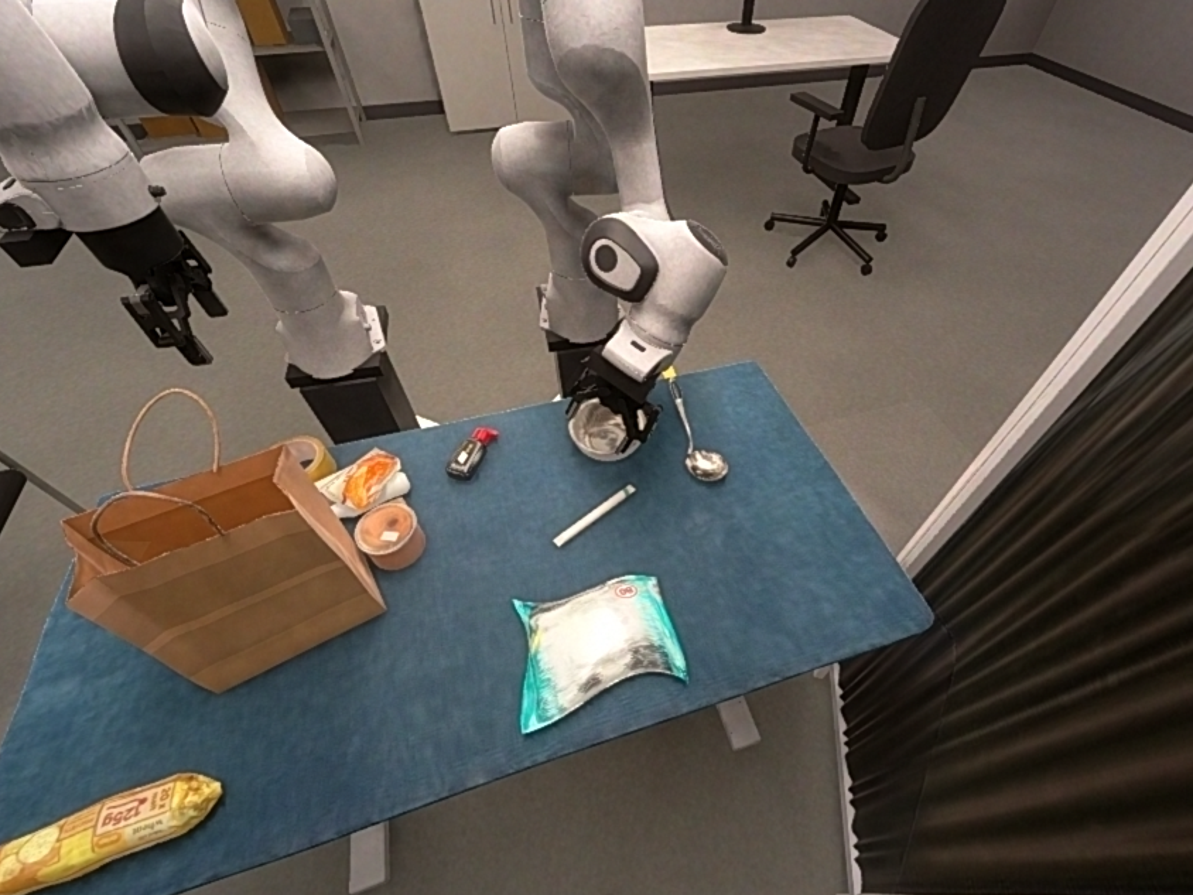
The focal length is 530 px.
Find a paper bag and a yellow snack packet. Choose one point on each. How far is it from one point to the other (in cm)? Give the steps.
Paper bag: at (194, 588), depth ~ 55.8 cm
Yellow snack packet: at (161, 800), depth ~ 56.7 cm
Gap across the image ~ 23.3 cm
Depth gap = 56.7 - 55.8 = 0.9 cm
Straight-line distance = sqrt(gap across the image**2 + depth gap**2) = sqrt(23.3**2 + 0.9**2) = 23.3 cm
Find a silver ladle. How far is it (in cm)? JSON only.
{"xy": [697, 460], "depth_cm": 93.6}
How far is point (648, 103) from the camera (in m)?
0.650
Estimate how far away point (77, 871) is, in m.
0.542
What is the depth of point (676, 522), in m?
0.861
